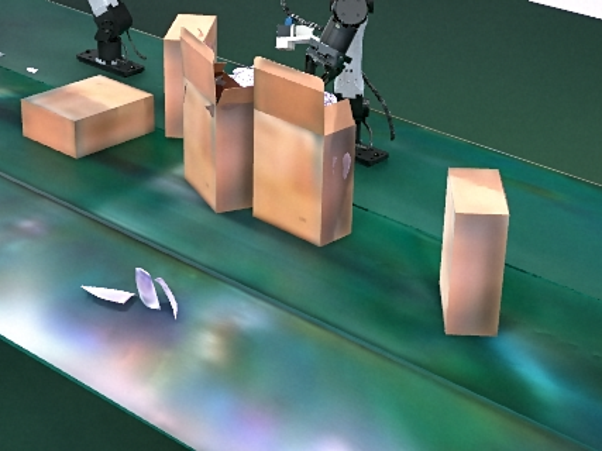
Need depth of the closed brown box located at (71, 124) from the camera. Answer in feet. Answer in JSON. Answer: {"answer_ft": 9.9}
What's farther from the viewpoint: point (485, 313) or point (7, 62)? Answer in JSON. Answer: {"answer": "point (7, 62)"}
Judging from the image, how far is point (420, 289) from the closed brown box located at (71, 124)? Answer in feet. Answer in JSON. Answer: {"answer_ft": 3.0}
What's the distance to point (420, 289) from the camera position? Answer in feet. Answer in JSON. Answer: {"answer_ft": 8.3}
Which is farther from the spot the photo was taken from, point (66, 331) or point (28, 2)? Answer in JSON. Answer: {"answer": "point (28, 2)"}
4 ft — is point (560, 262) closer than that to the camera? Answer in JSON. Answer: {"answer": false}
